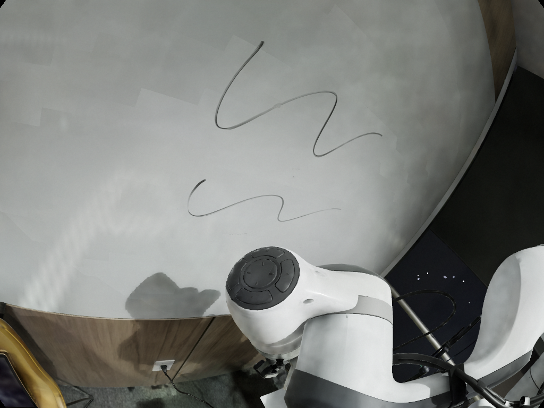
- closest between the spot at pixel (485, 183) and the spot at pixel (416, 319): The spot at pixel (485, 183)
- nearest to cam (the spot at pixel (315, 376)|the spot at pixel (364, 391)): The spot at pixel (364, 391)
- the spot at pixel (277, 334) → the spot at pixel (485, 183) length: 132 cm
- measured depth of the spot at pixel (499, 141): 78 cm
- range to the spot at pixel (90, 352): 48 cm
